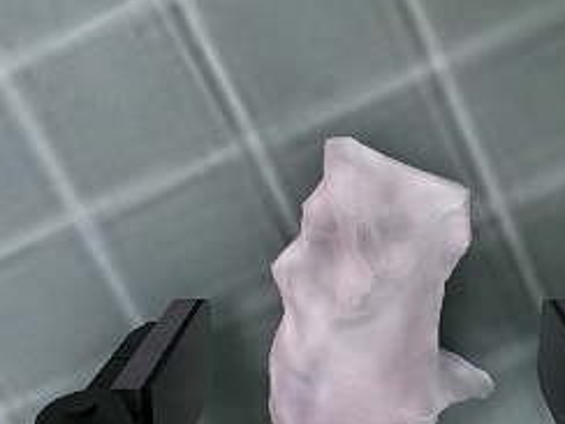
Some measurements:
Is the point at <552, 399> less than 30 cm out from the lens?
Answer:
yes
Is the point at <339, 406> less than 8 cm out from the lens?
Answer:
no
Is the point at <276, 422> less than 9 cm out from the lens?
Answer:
no
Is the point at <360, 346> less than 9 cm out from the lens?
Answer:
no
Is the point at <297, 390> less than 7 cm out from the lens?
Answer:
no
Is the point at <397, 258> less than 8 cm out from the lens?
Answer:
no
